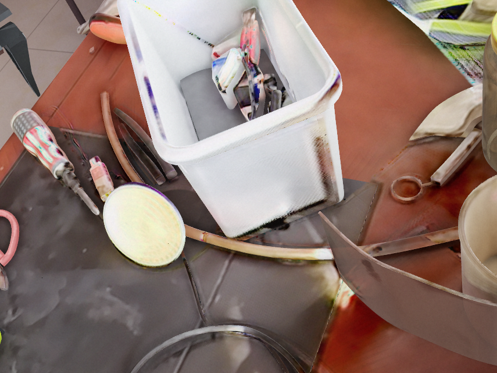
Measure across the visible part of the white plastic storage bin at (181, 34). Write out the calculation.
Physical size ≈ 14.2 cm
Edge pixels: (149, 129), (326, 52)
Apparent size = √((326 − 149)² + (129 − 52)²) = 193 px
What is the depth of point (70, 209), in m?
0.640
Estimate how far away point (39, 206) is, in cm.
65.7
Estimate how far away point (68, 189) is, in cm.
65.9
